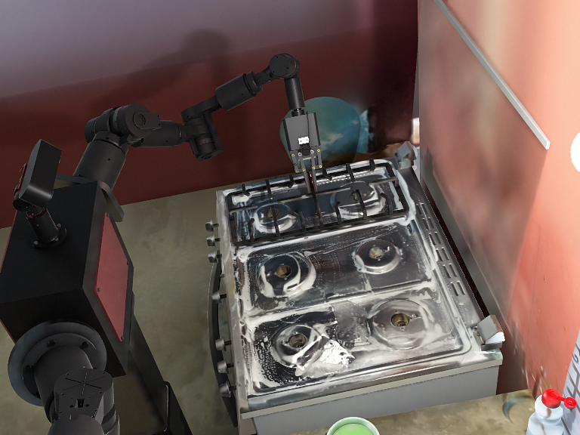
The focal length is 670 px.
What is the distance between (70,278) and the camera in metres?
1.22

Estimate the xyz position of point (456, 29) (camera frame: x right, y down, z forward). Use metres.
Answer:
(0.370, -0.418, 1.498)

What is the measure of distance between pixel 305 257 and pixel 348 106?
167.9 cm

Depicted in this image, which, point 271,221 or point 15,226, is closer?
point 15,226

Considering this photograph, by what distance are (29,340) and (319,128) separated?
2.27 meters

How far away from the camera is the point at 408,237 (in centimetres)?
182.7

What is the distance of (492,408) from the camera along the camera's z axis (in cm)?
149.4

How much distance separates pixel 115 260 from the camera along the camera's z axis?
1439mm

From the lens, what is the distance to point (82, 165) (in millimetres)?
1547

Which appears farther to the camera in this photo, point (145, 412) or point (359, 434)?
point (145, 412)

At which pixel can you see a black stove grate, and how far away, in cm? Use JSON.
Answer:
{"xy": [377, 217], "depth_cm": 186.3}

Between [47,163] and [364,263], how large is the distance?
0.87m

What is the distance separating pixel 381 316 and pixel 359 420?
0.27m

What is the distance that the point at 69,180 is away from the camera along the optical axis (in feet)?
4.87

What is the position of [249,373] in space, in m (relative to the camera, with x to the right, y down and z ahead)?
(-0.093, 0.360, 1.557)

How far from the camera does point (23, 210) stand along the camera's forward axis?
3.991 feet

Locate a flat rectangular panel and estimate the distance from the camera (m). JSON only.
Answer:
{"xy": [469, 139], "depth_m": 1.525}

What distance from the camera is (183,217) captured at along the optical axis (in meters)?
3.46

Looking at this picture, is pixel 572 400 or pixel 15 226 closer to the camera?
pixel 572 400
